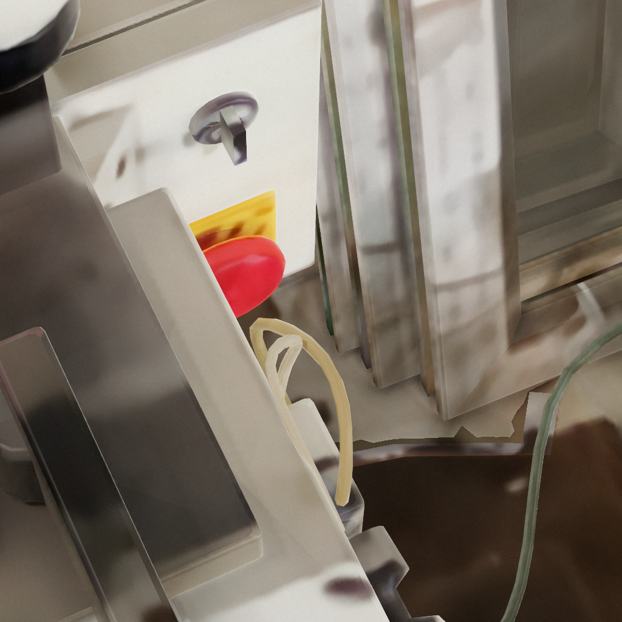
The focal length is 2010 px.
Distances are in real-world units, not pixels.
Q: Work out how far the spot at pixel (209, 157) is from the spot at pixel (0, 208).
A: 134 mm
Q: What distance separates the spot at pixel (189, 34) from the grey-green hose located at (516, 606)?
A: 537 mm
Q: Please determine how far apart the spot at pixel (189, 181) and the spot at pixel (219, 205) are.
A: 36 mm
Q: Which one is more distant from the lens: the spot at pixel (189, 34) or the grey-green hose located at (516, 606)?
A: the grey-green hose located at (516, 606)
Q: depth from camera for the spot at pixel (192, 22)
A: 827 mm
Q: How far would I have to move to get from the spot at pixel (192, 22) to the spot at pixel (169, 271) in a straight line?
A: 105 mm
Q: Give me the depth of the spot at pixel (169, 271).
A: 811 mm
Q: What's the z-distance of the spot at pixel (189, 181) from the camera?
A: 912 mm
